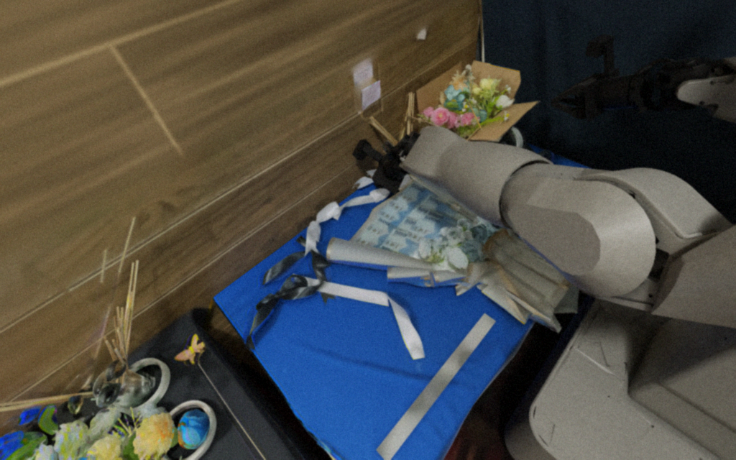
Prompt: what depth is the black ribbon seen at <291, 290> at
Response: About 697 mm.

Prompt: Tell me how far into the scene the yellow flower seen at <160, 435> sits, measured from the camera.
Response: Approximately 496 mm.

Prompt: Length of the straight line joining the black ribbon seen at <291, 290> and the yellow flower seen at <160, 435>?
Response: About 309 mm.

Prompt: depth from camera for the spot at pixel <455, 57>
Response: 933 mm.

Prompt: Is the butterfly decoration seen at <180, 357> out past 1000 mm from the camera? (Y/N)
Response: N

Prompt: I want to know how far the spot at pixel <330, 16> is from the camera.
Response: About 595 mm.

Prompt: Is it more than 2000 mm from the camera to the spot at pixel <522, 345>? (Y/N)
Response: N

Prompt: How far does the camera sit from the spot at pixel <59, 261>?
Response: About 478 mm from the camera.

